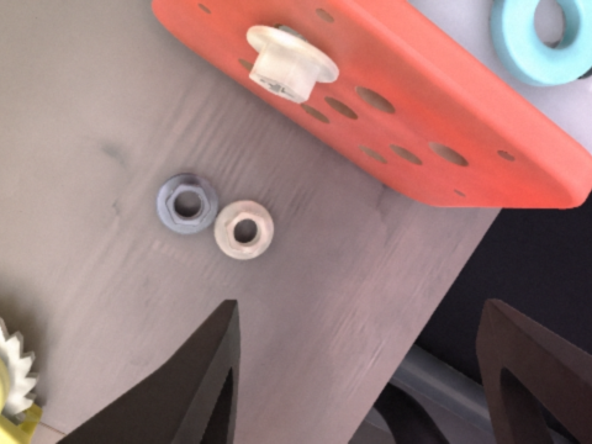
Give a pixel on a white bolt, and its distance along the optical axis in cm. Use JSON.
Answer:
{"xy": [286, 62], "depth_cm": 17.1}

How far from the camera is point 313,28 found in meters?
0.161

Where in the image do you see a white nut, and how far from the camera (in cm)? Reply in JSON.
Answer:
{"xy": [264, 234], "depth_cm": 29.0}

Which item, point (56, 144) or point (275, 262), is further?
point (275, 262)

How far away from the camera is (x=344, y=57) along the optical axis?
16.8 centimetres

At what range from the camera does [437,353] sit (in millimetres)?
619

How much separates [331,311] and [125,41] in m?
0.184

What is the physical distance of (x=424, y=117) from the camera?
17.7cm

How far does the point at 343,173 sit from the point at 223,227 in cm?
7.5

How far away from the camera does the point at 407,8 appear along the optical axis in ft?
0.462

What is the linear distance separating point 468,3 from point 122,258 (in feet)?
0.686

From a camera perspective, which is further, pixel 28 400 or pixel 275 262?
pixel 275 262

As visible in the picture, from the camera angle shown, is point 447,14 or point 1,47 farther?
point 1,47

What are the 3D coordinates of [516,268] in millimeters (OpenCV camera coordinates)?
(257, 54, 636)

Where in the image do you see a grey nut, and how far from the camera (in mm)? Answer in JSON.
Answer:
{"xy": [172, 215], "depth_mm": 277}

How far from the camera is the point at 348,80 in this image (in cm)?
18.6

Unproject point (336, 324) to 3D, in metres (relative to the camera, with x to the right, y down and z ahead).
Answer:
(0.024, 0.061, 0.321)

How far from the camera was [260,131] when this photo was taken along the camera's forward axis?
0.297 metres

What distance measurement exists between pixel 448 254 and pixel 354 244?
62 mm

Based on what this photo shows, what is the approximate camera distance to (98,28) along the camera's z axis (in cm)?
27.1
